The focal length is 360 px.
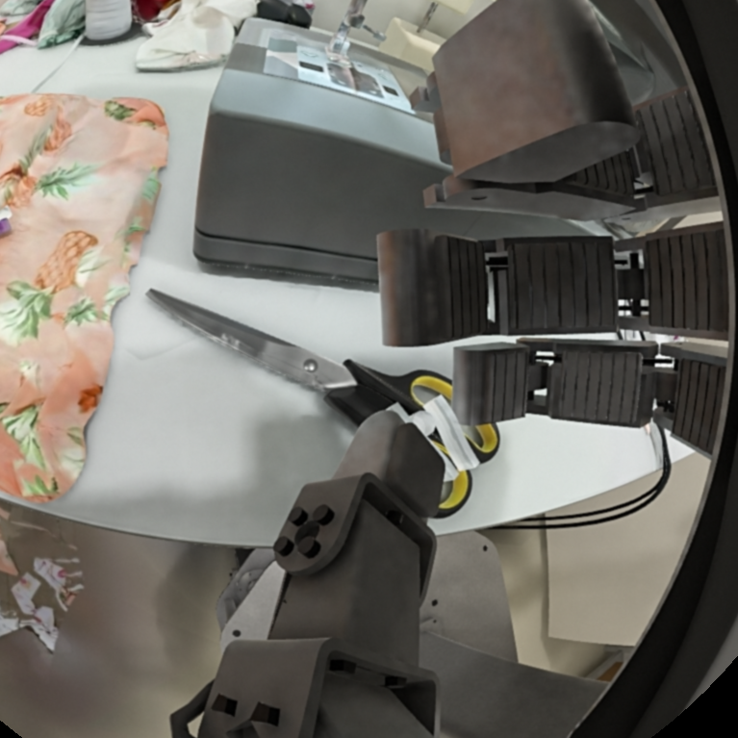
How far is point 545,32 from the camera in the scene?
25 millimetres

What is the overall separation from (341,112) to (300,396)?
0.465 feet

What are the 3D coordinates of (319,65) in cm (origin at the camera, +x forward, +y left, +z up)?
(14.7, 2.4, 16.7)

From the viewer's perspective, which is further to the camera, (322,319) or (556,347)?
(322,319)

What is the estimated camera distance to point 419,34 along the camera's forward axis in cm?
37.4

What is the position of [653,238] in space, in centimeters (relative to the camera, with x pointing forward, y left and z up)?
(6.4, -7.0, 2.8)

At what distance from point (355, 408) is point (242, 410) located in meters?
0.056

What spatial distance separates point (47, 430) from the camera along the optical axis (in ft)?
0.376

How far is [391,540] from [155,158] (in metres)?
0.268

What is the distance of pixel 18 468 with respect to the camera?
0.335 ft

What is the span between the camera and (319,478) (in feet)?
0.569

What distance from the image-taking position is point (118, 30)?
0.213 m

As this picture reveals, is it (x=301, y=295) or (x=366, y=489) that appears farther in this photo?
(x=301, y=295)

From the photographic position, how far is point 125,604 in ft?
1.990

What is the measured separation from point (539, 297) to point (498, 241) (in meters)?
0.018

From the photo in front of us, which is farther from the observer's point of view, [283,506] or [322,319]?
[322,319]

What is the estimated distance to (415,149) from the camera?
142mm
